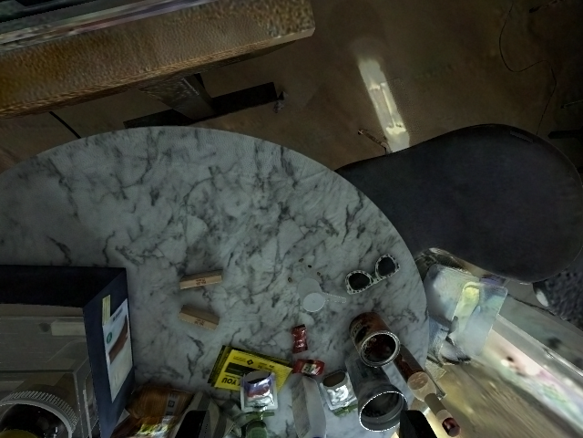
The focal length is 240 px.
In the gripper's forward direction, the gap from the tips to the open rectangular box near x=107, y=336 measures 28.0 centimeters.
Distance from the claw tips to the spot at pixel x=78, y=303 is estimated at 38.8 centimeters.
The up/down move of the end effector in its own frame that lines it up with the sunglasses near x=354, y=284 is 11.0 centimeters down.
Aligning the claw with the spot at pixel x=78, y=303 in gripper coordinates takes 29.8 centimeters left and 7.5 centimeters down.
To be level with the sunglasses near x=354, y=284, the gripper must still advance 39.3 centimeters.
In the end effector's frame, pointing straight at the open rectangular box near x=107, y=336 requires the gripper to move down.
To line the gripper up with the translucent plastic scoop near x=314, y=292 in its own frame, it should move 3.9 centimeters right and 10.8 centimeters down.
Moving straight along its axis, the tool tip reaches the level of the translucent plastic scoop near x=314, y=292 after 34.9 centimeters.
